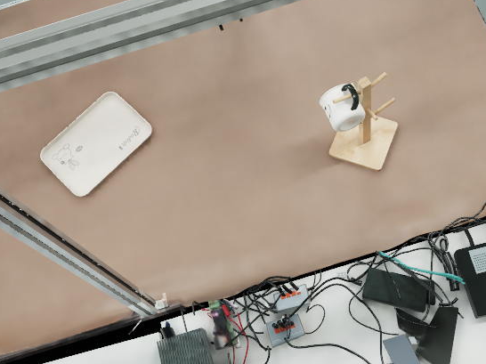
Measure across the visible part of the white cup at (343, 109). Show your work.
Actual span ≈ 11.7 cm
Edge pixels: (332, 88), (354, 127)
Span in the image = √((354 − 332)² + (127 − 88)²) = 45 px
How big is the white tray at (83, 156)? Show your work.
Actual span ≈ 30.8 cm
Edge pixels: (58, 177), (132, 108)
Span in the image = √((132 − 58)² + (177 − 108)²) = 101 px
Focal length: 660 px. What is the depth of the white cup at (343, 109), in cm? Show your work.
Depth = focal length × actual span / span in the image = 660 × 11.7 / 45 = 171.6 cm
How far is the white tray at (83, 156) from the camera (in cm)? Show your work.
Depth = focal length × actual span / span in the image = 660 × 30.8 / 101 = 201.3 cm
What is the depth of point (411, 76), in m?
1.959
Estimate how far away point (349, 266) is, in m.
1.794
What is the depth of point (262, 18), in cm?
209.7
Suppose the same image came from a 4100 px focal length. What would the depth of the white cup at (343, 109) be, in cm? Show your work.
Depth = focal length × actual span / span in the image = 4100 × 11.7 / 45 = 1066.0 cm
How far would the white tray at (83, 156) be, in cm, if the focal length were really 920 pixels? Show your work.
Depth = focal length × actual span / span in the image = 920 × 30.8 / 101 = 280.6 cm
